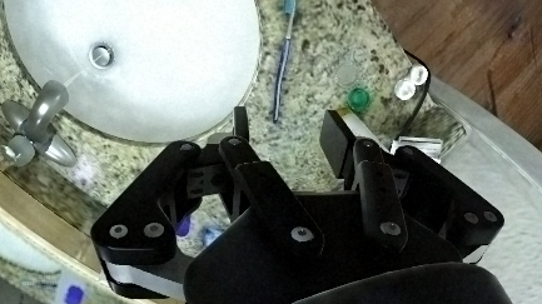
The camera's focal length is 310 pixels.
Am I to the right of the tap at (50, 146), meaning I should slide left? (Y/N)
Y
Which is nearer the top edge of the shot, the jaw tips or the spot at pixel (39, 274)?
The jaw tips are nearer the top of the shot than the spot at pixel (39, 274).
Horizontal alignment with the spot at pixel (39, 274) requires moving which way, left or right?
With respect to the fingers, the spot at pixel (39, 274) is located on the left.
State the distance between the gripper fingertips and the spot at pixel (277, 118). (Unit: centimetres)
The gap from the gripper tips to the spot at pixel (277, 118) is around 26.6 centimetres.
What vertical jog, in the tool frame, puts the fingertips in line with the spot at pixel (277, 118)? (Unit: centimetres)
For the arm to point straight at the spot at pixel (277, 118), its up/down shift in gripper coordinates is 10.9 centimetres down.
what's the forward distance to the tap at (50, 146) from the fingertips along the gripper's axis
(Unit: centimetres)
Projected onto the approach axis, the distance from the fingertips to the tap at (50, 146) comes to 22.4 centimetres.
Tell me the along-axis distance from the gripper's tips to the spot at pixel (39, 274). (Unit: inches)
The remaining forward travel before the fingers are even with the spot at pixel (39, 274) is 2.5 inches.
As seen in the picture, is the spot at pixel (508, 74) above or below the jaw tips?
In the picture, the spot at pixel (508, 74) is above the jaw tips.
